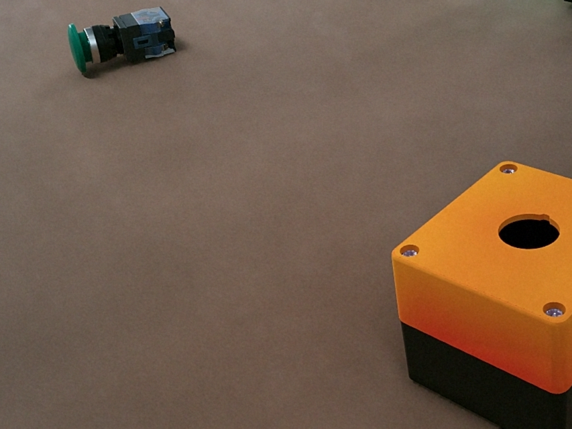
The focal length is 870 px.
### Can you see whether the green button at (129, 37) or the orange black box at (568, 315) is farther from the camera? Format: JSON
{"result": "green button"}

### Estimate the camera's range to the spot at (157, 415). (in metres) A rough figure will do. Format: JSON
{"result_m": 0.37}

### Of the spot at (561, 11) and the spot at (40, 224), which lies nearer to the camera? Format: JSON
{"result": "spot at (40, 224)"}

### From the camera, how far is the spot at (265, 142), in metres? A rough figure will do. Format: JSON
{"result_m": 0.55}

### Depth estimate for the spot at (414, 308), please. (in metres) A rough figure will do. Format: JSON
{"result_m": 0.33}

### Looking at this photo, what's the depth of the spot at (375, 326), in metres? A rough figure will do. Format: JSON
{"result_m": 0.39}

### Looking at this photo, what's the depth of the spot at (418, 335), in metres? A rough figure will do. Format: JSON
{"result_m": 0.34}

